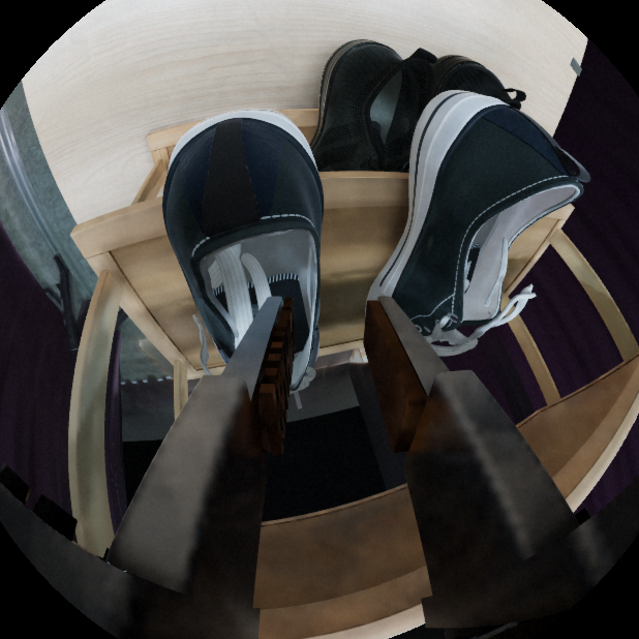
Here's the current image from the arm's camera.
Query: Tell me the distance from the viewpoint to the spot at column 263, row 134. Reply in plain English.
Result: 6.5 cm from the camera.
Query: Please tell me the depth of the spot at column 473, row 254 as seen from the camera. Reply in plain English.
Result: Somewhere near 15.4 cm.
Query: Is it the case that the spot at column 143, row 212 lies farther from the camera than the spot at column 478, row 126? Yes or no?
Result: Yes
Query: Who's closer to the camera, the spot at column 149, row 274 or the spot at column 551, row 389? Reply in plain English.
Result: The spot at column 149, row 274 is closer.
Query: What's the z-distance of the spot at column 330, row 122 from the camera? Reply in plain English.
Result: 20.3 cm, roughly.
